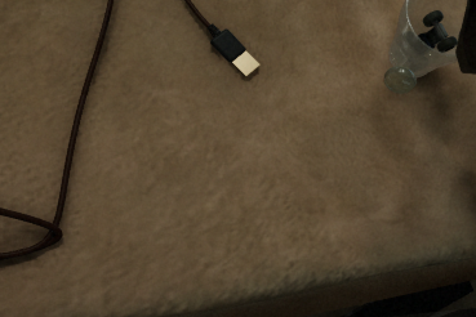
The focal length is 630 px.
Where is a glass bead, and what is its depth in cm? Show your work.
Pixel: (404, 75)
Opposite edges: (384, 79), (416, 79)
Span in pixels = 416 - 384 = 32 px
Physical span ≈ 2.0 cm
Distance = focal length * physical span / span in pixels = 630 * 2.0 / 32 = 39.4 cm
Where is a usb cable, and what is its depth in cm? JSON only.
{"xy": [222, 41], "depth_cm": 37.4}
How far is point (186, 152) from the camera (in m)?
0.351
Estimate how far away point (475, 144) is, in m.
0.404
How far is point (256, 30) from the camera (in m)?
0.389
